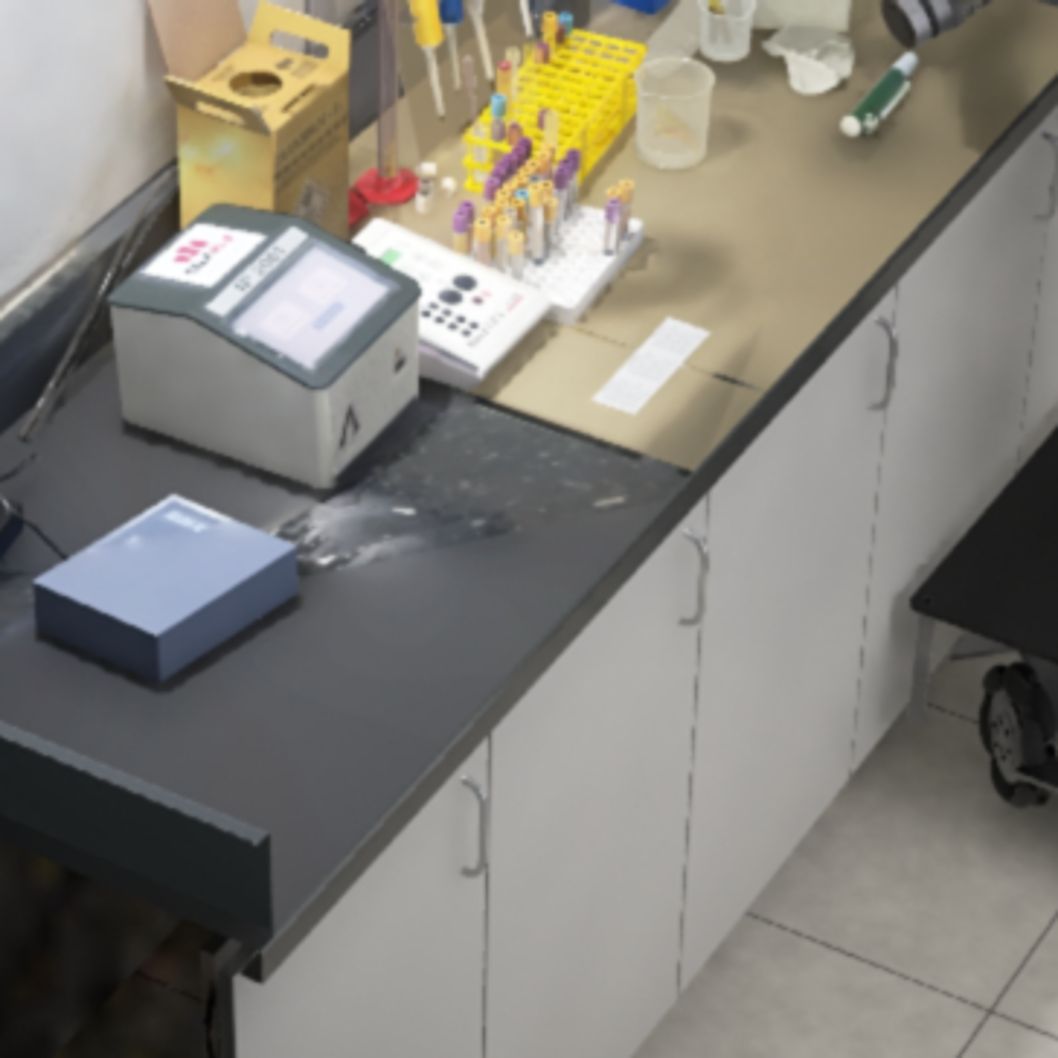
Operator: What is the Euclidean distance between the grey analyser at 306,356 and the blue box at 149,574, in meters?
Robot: around 0.28 m
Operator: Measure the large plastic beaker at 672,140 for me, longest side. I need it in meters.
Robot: around 0.12 m
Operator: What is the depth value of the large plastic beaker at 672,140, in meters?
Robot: around 4.14 m
